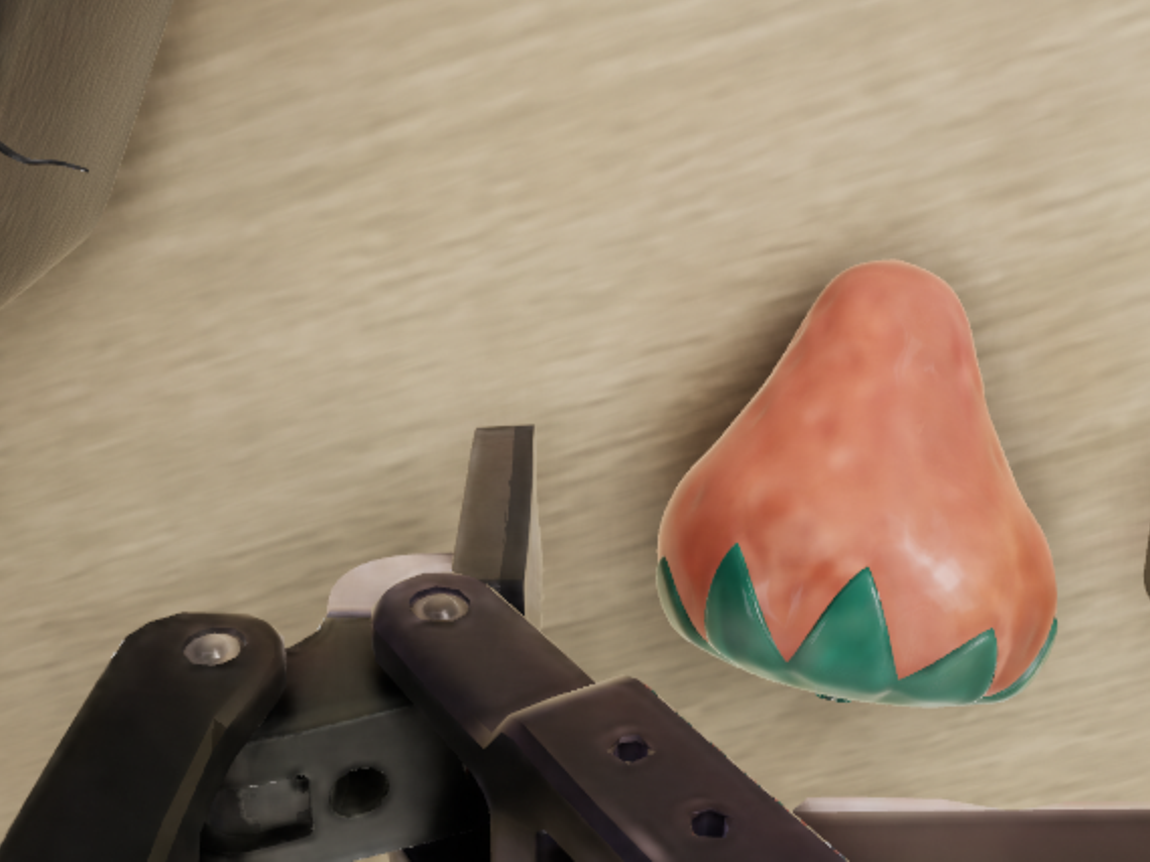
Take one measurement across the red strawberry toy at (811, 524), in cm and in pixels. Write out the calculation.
Actual span ~ 4.1 cm
Opposite edges: (656, 580), (1004, 456)
Apparent span = sqrt((1004 - 656)**2 + (580 - 456)**2) = 369 px
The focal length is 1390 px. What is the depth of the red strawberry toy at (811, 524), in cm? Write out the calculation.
Distance from the camera = focal length * actual span / apparent span = 1390 * 4.1 / 369 = 15.4 cm
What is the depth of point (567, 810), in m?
0.092
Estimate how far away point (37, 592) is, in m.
0.192
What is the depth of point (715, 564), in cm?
14.9
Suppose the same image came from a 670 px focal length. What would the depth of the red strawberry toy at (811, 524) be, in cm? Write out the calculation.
Distance from the camera = focal length * actual span / apparent span = 670 * 4.1 / 369 = 7.4 cm
